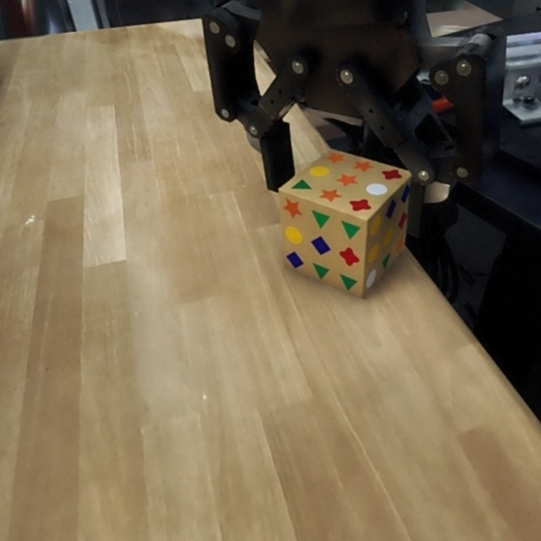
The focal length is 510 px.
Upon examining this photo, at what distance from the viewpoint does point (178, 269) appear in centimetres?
32.5

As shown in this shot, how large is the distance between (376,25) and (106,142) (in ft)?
1.049

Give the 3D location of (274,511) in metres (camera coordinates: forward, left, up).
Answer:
(0.204, -0.002, -0.098)

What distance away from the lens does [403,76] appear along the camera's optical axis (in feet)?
0.713

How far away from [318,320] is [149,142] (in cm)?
26.3

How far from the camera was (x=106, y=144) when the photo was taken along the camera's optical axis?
0.464 m

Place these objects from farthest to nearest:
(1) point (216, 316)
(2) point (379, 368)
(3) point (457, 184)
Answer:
(3) point (457, 184) > (1) point (216, 316) > (2) point (379, 368)

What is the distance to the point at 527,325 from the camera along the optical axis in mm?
470

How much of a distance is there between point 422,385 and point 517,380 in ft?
1.057

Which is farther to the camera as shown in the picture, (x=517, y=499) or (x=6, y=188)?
(x=6, y=188)

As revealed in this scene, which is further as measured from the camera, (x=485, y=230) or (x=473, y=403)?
(x=485, y=230)

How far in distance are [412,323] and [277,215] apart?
0.133 m

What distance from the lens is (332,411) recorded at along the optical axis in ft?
0.782

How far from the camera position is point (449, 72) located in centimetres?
20.0

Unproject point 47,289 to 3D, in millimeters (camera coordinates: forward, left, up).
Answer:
(318, 135, -12)

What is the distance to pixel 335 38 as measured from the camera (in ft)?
0.731

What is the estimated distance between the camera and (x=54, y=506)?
21.3 cm
